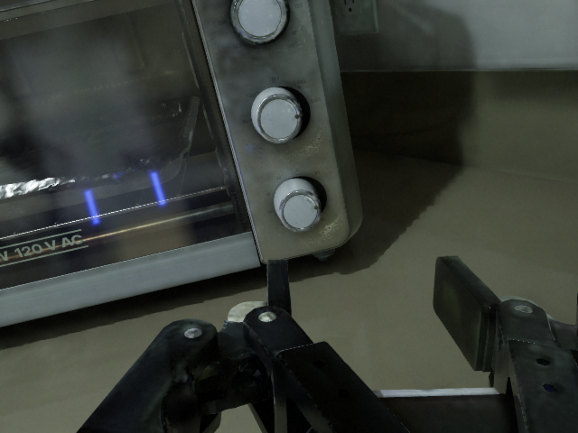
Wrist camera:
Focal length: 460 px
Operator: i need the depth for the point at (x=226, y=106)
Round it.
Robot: 31 cm, roughly.
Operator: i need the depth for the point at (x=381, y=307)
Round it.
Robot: 33 cm, roughly.
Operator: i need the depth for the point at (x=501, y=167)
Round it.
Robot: 48 cm, roughly.
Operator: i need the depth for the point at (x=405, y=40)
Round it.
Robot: 52 cm, roughly.
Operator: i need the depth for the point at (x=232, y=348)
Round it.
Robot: 11 cm, roughly.
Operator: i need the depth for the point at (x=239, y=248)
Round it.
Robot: 36 cm, roughly.
